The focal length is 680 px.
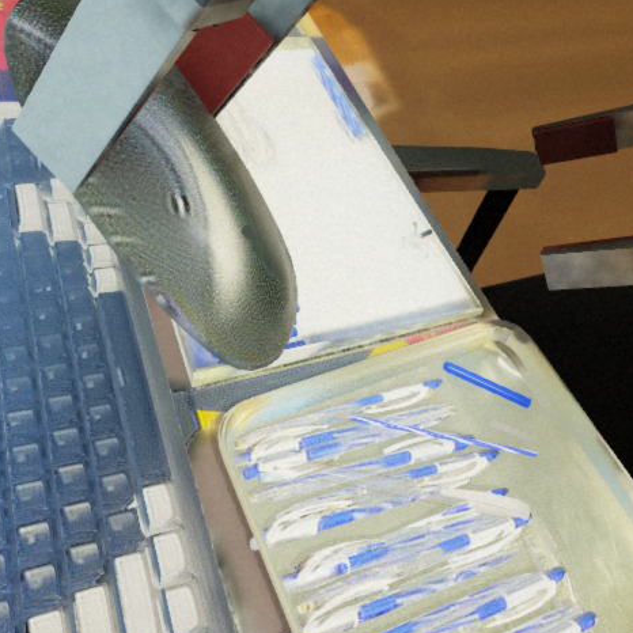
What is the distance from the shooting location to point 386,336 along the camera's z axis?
444 mm

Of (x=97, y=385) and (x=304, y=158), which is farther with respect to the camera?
(x=304, y=158)

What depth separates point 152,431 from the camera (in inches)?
13.92

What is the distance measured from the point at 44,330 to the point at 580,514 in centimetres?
31.7

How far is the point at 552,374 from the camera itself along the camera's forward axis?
1.429ft

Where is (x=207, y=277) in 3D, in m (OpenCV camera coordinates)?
(-0.031, -0.011, 0.189)

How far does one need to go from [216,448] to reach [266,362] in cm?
17.8

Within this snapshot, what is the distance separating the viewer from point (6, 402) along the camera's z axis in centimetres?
33.8

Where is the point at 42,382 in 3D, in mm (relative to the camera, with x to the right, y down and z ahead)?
(-142, 34, 349)

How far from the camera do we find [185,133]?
19.4cm

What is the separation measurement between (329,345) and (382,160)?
0.194 meters

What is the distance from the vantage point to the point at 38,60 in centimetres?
17.7

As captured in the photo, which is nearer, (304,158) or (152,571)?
(152,571)

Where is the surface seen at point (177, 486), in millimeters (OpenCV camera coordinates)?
(-71, 85, 350)

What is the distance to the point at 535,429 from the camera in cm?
42.8

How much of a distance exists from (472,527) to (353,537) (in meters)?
0.062

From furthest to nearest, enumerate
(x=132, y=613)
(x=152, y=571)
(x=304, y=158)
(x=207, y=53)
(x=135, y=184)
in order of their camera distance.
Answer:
(x=304, y=158), (x=152, y=571), (x=132, y=613), (x=207, y=53), (x=135, y=184)

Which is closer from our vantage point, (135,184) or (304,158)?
(135,184)

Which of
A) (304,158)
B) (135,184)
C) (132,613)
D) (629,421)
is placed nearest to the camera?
(135,184)

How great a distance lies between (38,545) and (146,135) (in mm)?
208

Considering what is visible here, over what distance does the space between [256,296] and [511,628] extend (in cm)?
25.4

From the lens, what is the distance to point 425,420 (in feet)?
1.328

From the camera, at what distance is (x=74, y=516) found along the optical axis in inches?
12.46
